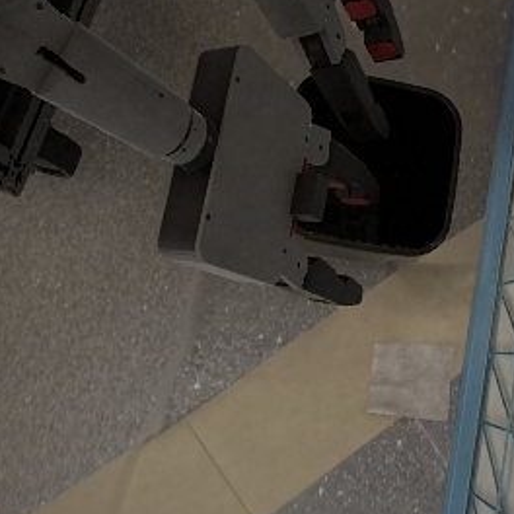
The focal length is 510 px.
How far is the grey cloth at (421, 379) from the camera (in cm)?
86.1
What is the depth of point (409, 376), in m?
0.851
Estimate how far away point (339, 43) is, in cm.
52.5
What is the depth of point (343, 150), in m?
0.557
